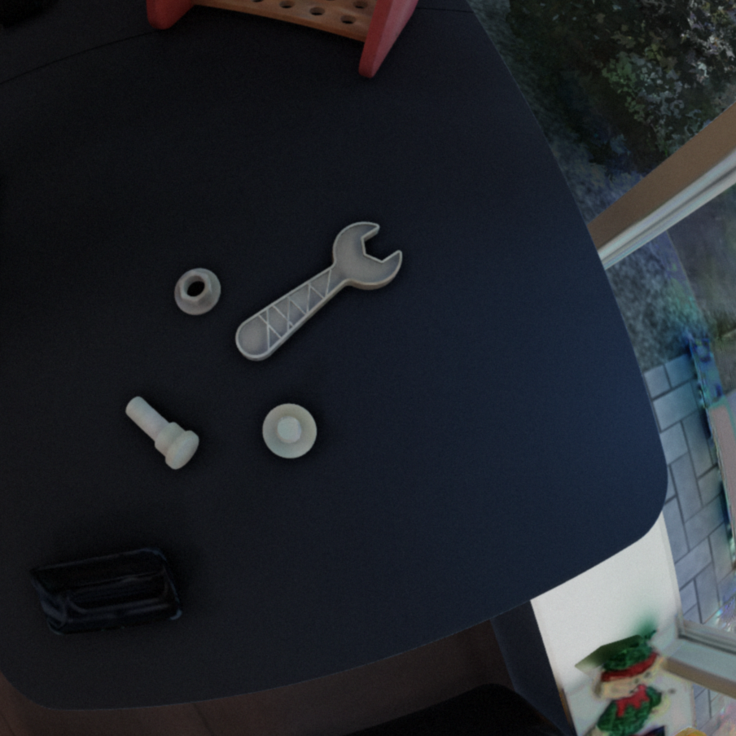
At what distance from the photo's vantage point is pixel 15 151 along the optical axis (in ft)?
0.932

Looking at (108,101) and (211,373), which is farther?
(108,101)

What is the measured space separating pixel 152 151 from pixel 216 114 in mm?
63

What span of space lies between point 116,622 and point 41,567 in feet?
0.199

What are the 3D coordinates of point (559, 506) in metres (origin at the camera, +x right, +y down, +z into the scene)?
(0.141, 0.107, 0.297)

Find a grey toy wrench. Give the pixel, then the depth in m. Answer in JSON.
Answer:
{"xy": [250, 335], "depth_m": 0.283}

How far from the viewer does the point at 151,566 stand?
24.7 centimetres

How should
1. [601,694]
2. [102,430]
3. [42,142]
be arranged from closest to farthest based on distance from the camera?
1. [102,430]
2. [42,142]
3. [601,694]

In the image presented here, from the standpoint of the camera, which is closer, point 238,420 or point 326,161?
point 238,420

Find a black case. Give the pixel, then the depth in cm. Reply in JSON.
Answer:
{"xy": [102, 596], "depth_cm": 23.4}

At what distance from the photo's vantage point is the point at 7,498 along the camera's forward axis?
239 millimetres

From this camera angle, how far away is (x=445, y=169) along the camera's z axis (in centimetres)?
33.8

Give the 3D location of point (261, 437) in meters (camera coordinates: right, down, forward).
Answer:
(-0.069, 0.045, 0.278)

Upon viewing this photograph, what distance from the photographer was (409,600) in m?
0.270

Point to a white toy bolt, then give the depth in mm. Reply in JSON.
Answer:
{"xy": [164, 433], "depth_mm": 248}

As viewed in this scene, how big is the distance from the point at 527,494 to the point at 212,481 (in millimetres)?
218

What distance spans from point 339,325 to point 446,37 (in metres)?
0.352

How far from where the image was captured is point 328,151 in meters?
0.325

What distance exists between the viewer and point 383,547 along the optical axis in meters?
0.275

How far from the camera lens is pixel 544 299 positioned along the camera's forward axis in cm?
32.8
